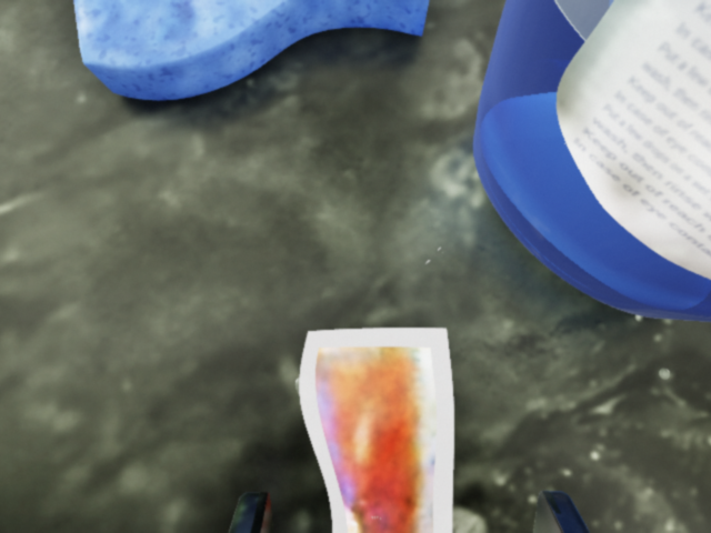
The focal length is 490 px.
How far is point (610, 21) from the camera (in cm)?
8.0
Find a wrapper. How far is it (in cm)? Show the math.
Location: (391, 464)
Edge pixels: (308, 430), (454, 430)
Size in the image = 454 - 308 = 146 px
Actual size: about 4.4 cm
Distance = focal length * actual size / size in the image = 490 * 4.4 / 146 = 14.8 cm
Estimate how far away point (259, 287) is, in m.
0.157
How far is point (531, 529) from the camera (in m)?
0.144
